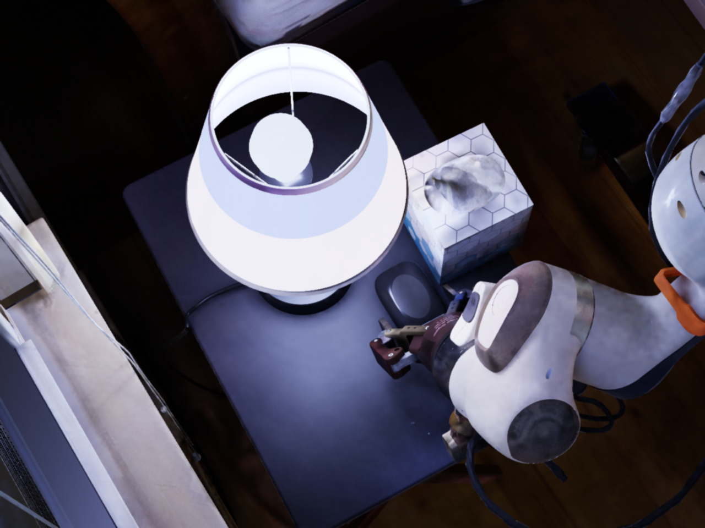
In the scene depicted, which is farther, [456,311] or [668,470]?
[668,470]

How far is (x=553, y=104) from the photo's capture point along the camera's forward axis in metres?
2.361

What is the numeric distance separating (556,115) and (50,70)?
903 mm

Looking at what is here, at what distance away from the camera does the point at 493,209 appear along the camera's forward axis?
1.452 meters

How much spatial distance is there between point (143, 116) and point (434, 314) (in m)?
1.026

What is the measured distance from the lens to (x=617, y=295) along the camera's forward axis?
126.1cm

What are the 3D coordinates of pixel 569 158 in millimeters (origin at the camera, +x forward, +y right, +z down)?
(2326, 374, -182)

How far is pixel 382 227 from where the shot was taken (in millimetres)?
1286

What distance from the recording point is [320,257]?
4.120 ft

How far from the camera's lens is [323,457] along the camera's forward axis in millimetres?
1495

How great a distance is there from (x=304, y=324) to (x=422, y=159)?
238mm

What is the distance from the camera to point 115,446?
4.322 feet

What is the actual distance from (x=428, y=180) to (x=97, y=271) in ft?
3.167

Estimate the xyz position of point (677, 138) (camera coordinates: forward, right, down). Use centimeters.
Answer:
(108.9, 26.3, -10.2)

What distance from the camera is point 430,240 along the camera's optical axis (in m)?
1.488

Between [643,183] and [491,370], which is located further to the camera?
[643,183]
